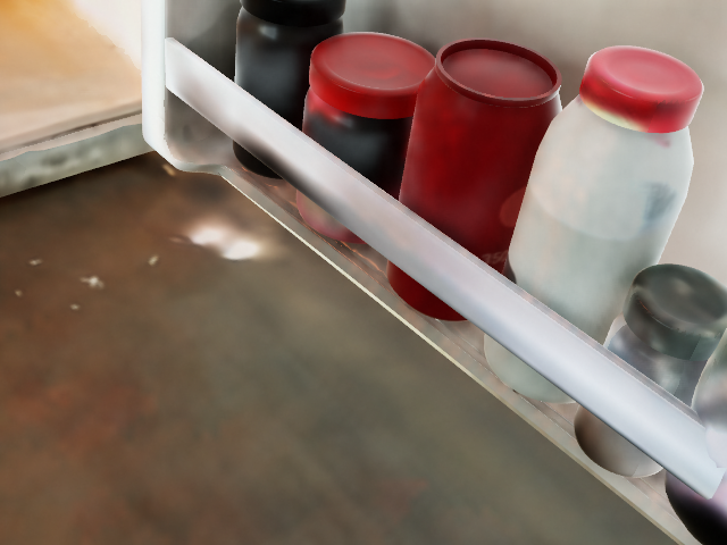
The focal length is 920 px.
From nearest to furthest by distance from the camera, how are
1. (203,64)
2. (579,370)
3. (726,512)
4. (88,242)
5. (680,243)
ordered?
(726,512) < (579,370) < (680,243) < (203,64) < (88,242)

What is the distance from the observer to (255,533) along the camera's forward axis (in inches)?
18.66

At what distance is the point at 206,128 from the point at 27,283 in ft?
0.505

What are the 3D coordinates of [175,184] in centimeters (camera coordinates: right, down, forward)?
(-13.9, -6.5, 67.9)

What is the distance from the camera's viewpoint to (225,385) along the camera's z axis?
1.785ft

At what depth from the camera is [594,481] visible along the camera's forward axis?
0.530m

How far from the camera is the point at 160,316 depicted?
0.578 meters

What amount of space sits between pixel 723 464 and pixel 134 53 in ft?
1.731

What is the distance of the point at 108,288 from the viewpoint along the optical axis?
23.19 inches

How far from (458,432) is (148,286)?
21.9 centimetres

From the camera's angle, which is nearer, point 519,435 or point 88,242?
point 519,435

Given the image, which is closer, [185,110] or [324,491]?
[324,491]

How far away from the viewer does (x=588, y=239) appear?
35.6 centimetres

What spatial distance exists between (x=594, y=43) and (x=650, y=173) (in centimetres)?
10.4

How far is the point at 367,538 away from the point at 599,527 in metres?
0.130

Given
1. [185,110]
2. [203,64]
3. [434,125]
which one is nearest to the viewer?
[434,125]

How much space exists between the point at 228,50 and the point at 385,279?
165 millimetres

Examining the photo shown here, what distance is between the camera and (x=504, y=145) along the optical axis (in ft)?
1.245

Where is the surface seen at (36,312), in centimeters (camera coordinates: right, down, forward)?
(-20.0, 2.5, 56.5)

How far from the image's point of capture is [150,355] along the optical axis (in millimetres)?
553

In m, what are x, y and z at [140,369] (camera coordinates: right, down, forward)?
(-0.132, 0.057, 0.544)

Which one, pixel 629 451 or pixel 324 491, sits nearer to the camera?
pixel 629 451

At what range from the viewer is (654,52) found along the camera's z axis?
1.162 feet
